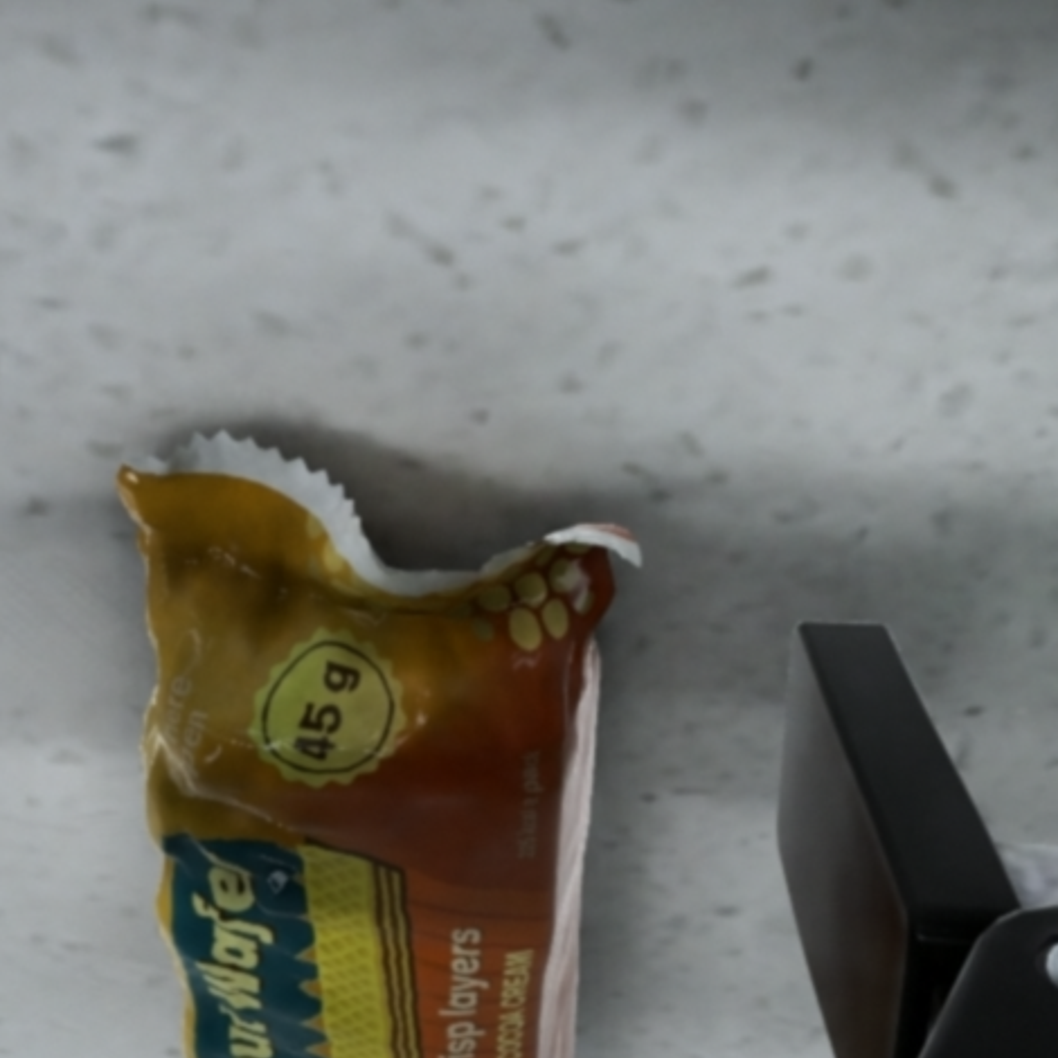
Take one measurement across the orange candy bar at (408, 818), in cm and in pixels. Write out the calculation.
True size ≈ 4.2 cm
Endpoints: (146, 818), (589, 818)
Apparent size = 589 − 146 = 443 px
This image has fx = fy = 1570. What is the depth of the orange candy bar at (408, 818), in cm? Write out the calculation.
Distance = focal length × true size ÷ apparent size = 1570 × 4.2 ÷ 443 = 14.9 cm
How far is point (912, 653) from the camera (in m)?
0.162
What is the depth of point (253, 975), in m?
0.154
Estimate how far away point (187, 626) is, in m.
0.139
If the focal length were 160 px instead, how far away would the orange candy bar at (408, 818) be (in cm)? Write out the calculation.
Distance = focal length × true size ÷ apparent size = 160 × 4.2 ÷ 443 = 1.5 cm
